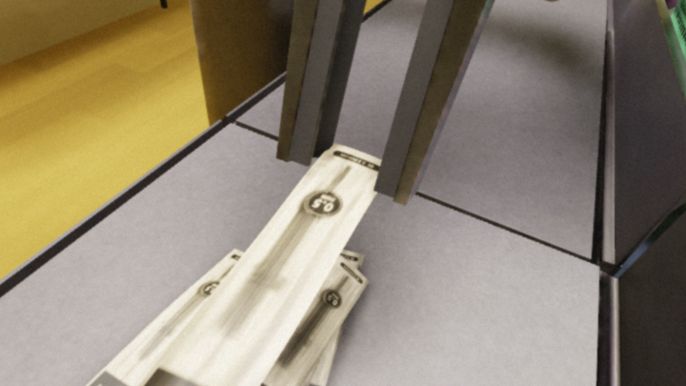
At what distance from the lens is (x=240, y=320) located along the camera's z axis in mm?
109

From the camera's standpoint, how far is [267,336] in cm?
10.7

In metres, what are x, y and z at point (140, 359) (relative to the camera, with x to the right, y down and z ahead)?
(-0.106, 0.088, 0.226)

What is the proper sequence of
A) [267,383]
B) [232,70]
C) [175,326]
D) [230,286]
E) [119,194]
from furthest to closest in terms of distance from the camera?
[232,70], [119,194], [175,326], [267,383], [230,286]

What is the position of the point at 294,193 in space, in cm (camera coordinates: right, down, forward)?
(-1.6, 0.0, 14.4)

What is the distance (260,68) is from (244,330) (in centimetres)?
53.6

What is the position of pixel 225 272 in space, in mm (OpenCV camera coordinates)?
(-73, 50, 268)

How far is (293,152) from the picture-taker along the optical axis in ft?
0.485

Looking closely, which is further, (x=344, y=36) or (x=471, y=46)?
(x=344, y=36)

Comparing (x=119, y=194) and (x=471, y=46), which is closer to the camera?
(x=471, y=46)

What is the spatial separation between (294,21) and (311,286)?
8.2 cm

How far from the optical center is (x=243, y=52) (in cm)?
58.0

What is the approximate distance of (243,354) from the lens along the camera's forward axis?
0.338 ft

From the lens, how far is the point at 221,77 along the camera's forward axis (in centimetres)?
60.8

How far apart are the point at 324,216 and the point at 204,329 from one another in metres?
0.048

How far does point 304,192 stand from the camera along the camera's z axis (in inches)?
5.65

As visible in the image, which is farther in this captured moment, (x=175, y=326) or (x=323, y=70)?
(x=175, y=326)

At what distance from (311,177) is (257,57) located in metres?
0.481

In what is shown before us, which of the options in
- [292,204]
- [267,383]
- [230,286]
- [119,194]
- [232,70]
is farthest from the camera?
[232,70]

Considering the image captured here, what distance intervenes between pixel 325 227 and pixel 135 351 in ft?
0.529

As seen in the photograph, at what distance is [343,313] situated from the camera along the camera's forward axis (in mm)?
250

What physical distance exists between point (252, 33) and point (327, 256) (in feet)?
1.654

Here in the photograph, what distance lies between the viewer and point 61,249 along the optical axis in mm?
288
